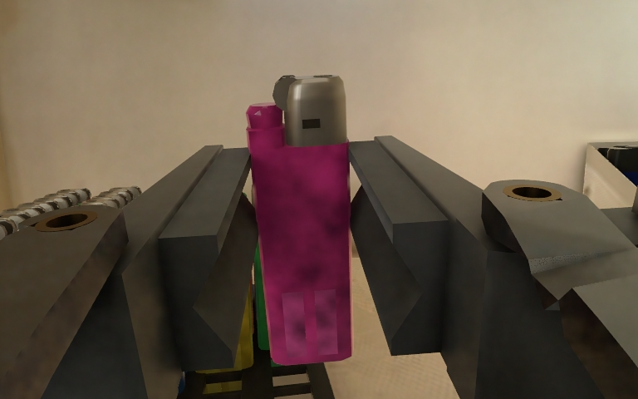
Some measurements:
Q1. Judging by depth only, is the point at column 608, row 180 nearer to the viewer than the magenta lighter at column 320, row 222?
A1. No

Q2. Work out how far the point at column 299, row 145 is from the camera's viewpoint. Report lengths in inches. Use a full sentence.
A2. The distance from the camera to the point at column 299, row 145 is 3.9 in.

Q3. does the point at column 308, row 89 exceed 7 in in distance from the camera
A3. No

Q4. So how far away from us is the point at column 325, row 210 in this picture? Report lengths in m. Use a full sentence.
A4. The point at column 325, row 210 sits 0.105 m from the camera.

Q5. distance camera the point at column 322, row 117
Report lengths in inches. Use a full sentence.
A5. From where the picture was taken, the point at column 322, row 117 is about 3.8 in away.

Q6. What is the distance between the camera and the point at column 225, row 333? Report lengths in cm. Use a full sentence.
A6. Seen from the camera, the point at column 225, row 333 lies at a depth of 6.3 cm.

